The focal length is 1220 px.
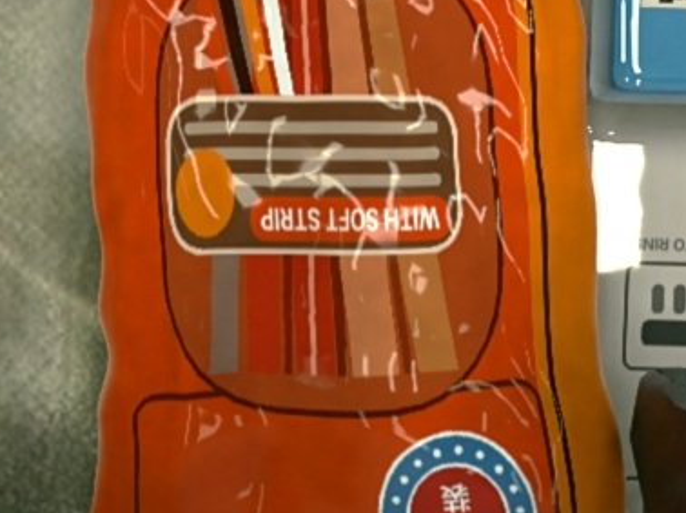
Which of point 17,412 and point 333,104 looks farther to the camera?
point 17,412

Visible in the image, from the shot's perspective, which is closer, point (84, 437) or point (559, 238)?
point (559, 238)

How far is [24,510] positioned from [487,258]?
0.255 feet

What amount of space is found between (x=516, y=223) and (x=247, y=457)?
4.3 centimetres

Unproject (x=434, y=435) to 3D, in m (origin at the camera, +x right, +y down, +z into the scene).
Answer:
(0.011, 0.021, 0.142)

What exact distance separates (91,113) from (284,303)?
0.109 ft

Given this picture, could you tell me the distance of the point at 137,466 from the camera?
151 millimetres

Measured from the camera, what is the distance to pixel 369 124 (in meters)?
0.141

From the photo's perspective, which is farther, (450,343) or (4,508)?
(4,508)

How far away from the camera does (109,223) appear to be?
14.8cm

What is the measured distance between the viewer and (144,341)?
0.482 ft

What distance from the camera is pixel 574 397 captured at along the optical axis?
0.142 meters

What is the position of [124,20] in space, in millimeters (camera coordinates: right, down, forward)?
(-25, -27, 144)

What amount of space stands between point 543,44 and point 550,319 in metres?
0.031

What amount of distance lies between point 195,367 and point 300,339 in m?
0.013

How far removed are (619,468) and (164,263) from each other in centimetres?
6.0

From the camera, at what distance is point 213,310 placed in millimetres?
144

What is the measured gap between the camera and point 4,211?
0.556ft

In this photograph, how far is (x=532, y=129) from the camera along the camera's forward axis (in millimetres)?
138

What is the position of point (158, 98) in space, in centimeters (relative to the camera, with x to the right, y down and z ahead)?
(-2.1, -1.8, 14.3)

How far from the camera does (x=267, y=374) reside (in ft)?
0.475
